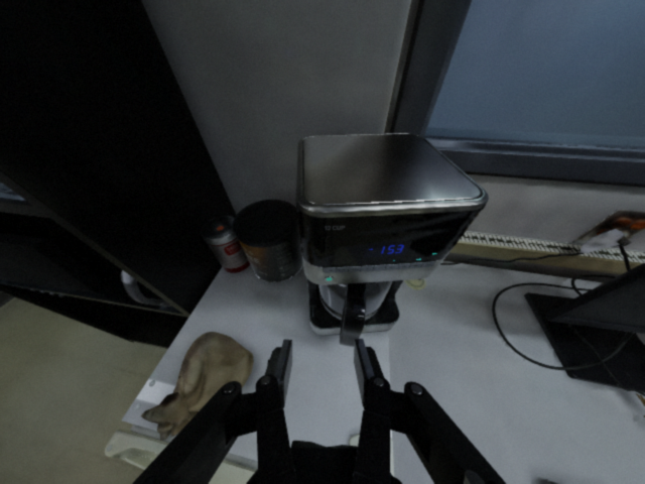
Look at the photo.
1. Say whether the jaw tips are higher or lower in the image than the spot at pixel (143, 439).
Higher
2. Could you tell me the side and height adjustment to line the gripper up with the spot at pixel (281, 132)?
Left 0.093 meters, up 0.298 meters
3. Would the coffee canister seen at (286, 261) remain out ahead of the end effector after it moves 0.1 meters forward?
Yes
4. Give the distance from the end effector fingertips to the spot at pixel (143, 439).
About 0.438 meters
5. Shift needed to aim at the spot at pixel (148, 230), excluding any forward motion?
Left 0.334 meters, up 0.081 meters
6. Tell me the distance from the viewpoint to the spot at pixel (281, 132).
About 0.438 meters
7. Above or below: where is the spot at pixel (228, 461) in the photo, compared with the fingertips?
Below
